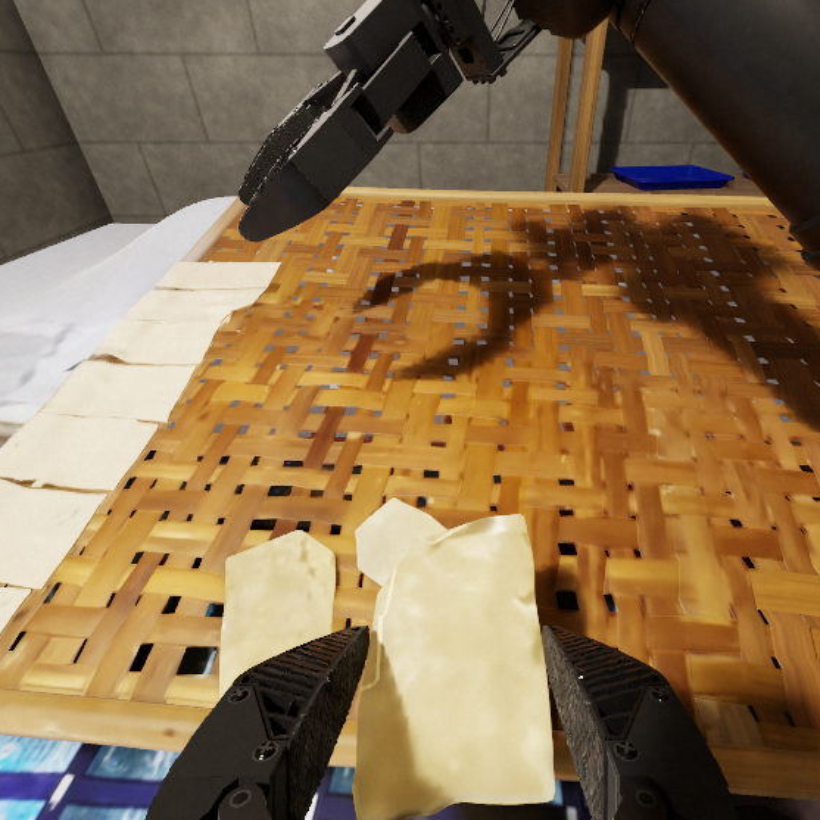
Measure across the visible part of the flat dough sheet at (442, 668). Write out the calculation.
True size ≈ 6.8 cm
Endpoints: (363, 677), (544, 657)
Size in pixels = √((544 − 363)² + (677 − 657)²) = 182 px
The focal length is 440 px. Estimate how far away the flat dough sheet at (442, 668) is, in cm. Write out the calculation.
Depth = focal length × true size ÷ size in pixels = 440 × 6.8 ÷ 182 = 16.4 cm
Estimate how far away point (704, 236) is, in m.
0.541
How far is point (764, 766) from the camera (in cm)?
21.6
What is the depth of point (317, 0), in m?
1.353
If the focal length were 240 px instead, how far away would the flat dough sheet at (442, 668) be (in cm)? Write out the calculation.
Depth = focal length × true size ÷ size in pixels = 240 × 6.8 ÷ 182 = 9.0 cm
